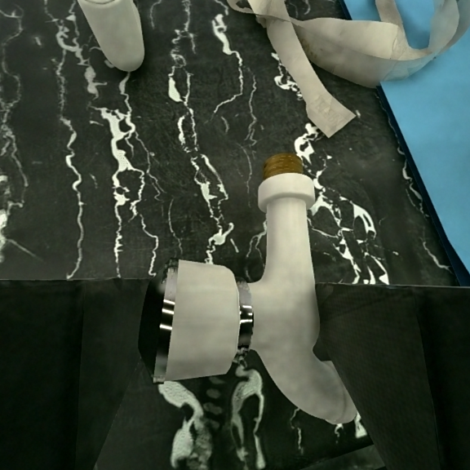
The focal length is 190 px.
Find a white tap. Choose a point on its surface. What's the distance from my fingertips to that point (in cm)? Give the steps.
Where the fingertips would meet: at (233, 276), depth: about 8.5 cm
White tap: at (225, 322), depth: about 5.6 cm
Ahead = object depth - fingertip depth = 5.6 - 8.5 = -2.9 cm
Right of the fingertips: about -0.3 cm
Down from the fingertips: about 0.8 cm
Distance = sqrt(ahead^2 + right^2 + down^2) = sqrt((-2.9)^2 + (-0.3)^2 + 0.8^2) = 3.0 cm
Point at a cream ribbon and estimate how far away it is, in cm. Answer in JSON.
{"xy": [299, 42], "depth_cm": 18.2}
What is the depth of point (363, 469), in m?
0.126
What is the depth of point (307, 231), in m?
0.087
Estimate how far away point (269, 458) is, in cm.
11.6
